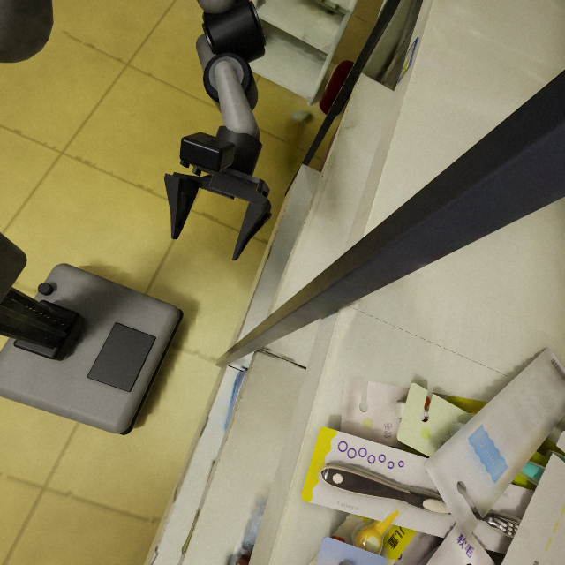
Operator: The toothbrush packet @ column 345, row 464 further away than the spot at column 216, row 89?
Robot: no
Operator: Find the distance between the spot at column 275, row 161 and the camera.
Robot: The distance from the camera to the spot at column 275, row 161 is 180.6 cm.
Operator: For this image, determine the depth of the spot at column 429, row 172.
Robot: The depth of the spot at column 429, row 172 is 41.3 cm.
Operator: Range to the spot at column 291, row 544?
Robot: The spot at column 291, row 544 lies at roughly 26.6 cm from the camera.
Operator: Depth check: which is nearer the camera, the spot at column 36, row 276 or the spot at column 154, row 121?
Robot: Looking at the spot at column 36, row 276 and the spot at column 154, row 121, what sits nearer the lens is the spot at column 36, row 276.
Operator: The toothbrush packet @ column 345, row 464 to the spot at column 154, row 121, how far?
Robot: The straight-line distance between the toothbrush packet @ column 345, row 464 and the spot at column 154, row 121 is 183.1 cm.
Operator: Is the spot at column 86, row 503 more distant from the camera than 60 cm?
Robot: yes
